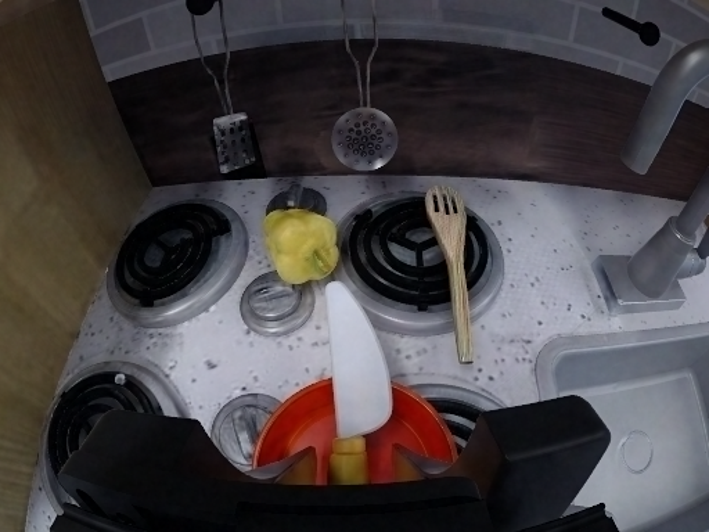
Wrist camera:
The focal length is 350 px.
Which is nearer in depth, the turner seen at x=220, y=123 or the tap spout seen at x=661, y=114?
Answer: The tap spout.
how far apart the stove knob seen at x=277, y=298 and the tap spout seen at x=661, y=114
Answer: 25.3 cm.
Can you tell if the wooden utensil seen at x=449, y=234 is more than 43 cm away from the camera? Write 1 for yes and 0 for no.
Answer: 0
